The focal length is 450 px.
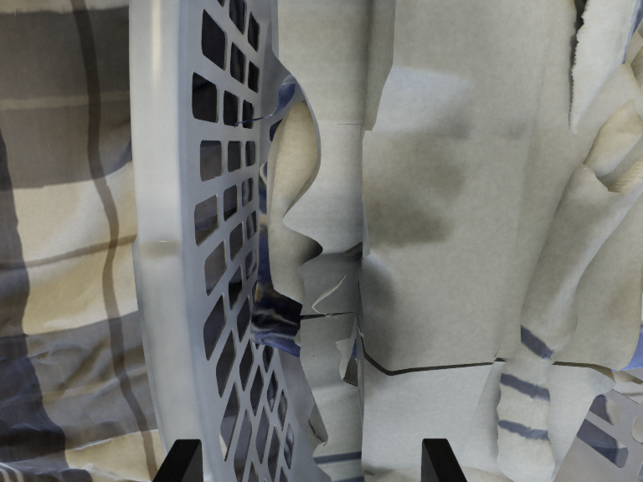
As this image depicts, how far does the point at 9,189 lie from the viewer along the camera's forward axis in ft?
1.34

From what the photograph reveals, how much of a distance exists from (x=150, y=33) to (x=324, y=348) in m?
0.19

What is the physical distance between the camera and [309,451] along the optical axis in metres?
0.49

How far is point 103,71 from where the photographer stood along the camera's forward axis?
40.7 centimetres

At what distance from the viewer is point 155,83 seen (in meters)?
0.19

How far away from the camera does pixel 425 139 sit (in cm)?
19.5

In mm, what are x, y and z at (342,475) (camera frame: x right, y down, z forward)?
(15, 174, 334)

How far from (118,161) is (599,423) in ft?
1.71

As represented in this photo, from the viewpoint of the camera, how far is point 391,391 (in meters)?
0.24

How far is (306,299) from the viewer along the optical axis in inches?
10.32

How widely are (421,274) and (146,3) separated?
6.48 inches

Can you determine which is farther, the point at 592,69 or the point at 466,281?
the point at 466,281

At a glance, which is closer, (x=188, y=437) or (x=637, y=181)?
(x=637, y=181)

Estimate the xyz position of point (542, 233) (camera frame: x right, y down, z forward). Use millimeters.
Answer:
(99, -4, 202)

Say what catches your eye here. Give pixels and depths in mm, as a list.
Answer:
- white laundry basket (159, 48): 191 mm

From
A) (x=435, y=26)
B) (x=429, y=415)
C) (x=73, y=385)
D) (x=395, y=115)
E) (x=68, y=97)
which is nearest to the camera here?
(x=435, y=26)

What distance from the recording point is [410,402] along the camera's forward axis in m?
0.24

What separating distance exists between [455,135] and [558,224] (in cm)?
6.2
